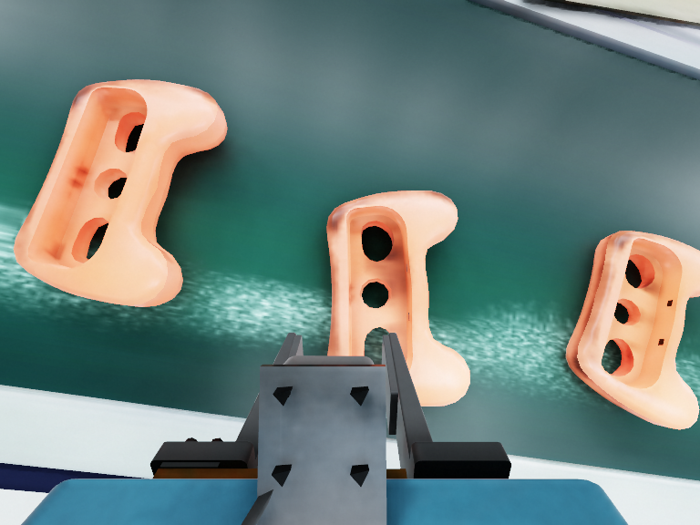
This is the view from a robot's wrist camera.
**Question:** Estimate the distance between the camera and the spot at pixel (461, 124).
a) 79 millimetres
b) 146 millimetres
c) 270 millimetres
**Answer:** c

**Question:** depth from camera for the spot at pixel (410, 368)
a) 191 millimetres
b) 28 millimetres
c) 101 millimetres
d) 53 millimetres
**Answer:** a

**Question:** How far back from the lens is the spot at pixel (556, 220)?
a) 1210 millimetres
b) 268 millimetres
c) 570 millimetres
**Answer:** b

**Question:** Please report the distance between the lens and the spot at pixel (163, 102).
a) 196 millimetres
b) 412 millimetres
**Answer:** a

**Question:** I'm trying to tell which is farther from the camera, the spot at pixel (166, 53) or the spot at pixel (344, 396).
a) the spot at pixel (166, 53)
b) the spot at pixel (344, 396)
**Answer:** a

